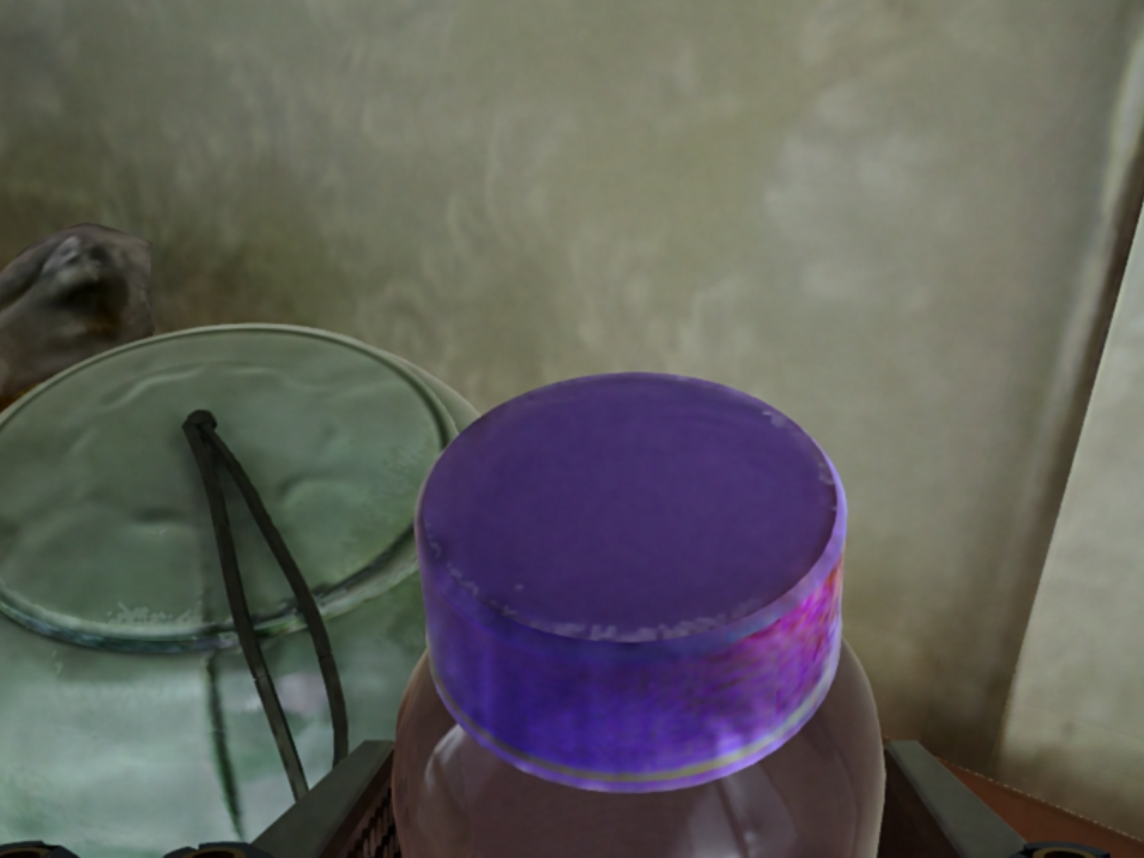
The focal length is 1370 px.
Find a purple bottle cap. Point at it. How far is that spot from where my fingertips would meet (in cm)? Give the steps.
Where the fingertips would meet: at (640, 805), depth ≈ 19.7 cm
Purple bottle cap: at (672, 526), depth ≈ 14.4 cm
Ahead = object depth - fingertip depth = 14.4 - 19.7 = -5.3 cm
Right of the fingertips ≈ 0.3 cm
Down from the fingertips ≈ -4.5 cm
Total distance = sqrt(ahead^2 + right^2 + down^2) = sqrt((-5.3)^2 + 0.3^2 + (-4.5)^2) = 7.0 cm
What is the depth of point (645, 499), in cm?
14.7
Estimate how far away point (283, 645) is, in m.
0.238
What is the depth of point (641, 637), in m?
0.131
